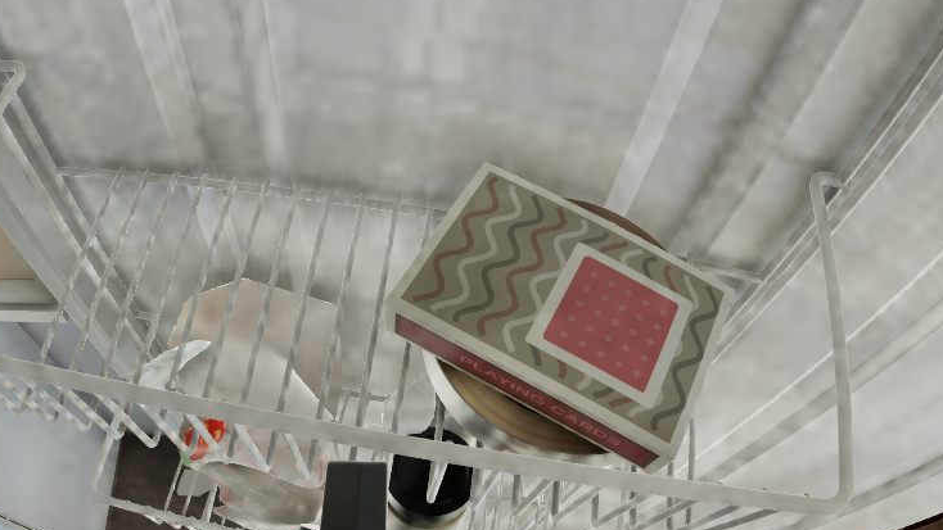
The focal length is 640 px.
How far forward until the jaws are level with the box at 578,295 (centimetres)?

7.4 cm

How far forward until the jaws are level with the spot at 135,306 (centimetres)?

23.6 cm

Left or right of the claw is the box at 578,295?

Right

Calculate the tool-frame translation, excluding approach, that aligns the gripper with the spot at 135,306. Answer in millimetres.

Left: 148 mm and down: 75 mm

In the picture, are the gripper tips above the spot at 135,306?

No

